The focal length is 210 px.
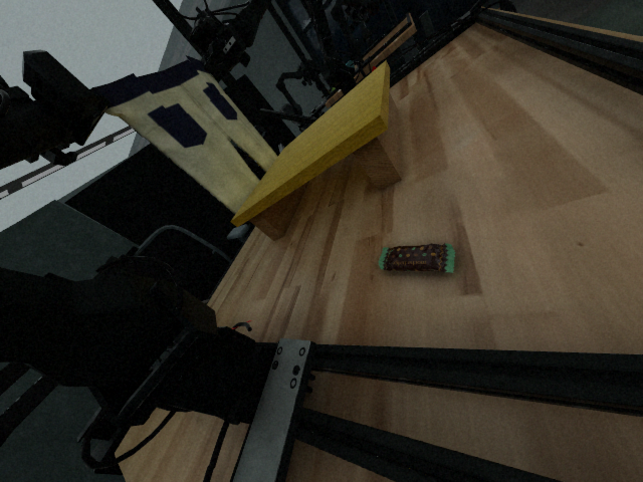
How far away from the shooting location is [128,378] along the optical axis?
17.0cm

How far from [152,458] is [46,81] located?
501 millimetres

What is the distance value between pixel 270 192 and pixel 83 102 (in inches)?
10.00

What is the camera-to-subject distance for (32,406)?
1.447 feet

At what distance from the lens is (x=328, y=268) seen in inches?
12.10

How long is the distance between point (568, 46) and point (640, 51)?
0.296 ft

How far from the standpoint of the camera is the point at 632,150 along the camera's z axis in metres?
0.157

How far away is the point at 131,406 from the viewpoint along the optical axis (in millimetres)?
154

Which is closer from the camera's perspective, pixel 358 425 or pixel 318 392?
pixel 358 425

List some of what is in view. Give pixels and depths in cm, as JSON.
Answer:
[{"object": "short trousers", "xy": [187, 117], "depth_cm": 45.6}, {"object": "dark brown candy", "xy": [398, 259], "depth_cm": 21.7}, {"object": "yellow wooden platform", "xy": [346, 128], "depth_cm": 31.8}]

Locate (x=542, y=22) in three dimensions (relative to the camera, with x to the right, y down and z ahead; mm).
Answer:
(330, -327, 314)

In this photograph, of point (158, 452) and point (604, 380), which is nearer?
point (604, 380)

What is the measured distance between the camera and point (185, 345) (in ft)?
0.539

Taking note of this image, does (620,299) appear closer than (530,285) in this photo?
Yes

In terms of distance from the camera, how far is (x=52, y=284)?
0.140 meters

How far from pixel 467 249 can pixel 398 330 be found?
0.097 meters

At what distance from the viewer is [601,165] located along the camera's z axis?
0.537 ft

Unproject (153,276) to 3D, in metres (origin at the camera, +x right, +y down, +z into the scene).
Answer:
(-0.973, 0.206, 1.214)
